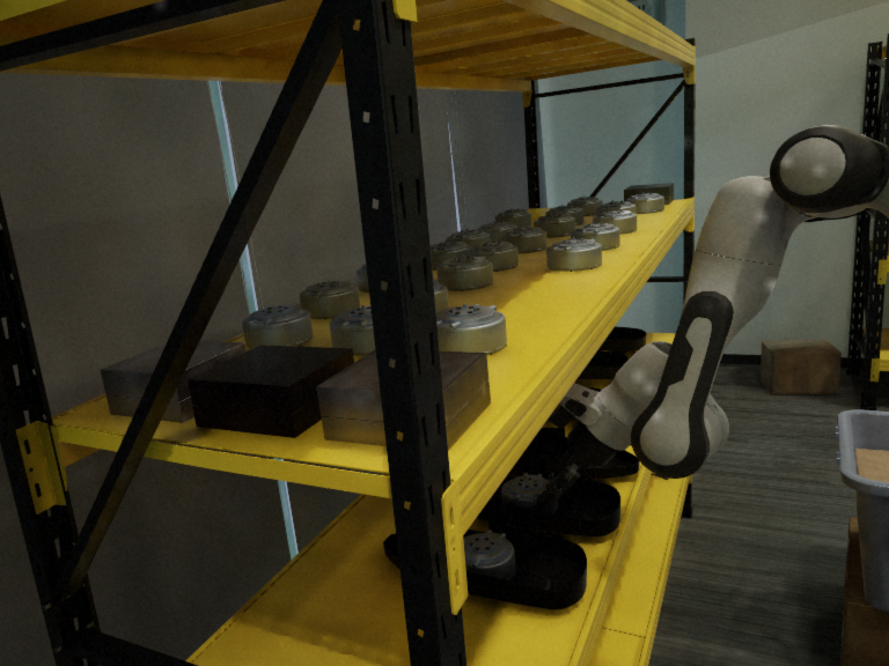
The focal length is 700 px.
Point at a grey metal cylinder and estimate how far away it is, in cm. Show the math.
Location: (474, 269)
Endpoints: (437, 272), (492, 272)
Size in pixels = 492 - 437 = 55 px
Physical size ≈ 9.2 cm
Depth = focal length · physical size / size in pixels = 700 · 9.2 / 55 = 117.1 cm
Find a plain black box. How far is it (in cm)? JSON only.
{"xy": [269, 399], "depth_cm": 63.7}
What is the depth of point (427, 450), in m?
0.476
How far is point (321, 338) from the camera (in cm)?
97.8
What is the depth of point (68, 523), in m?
0.785
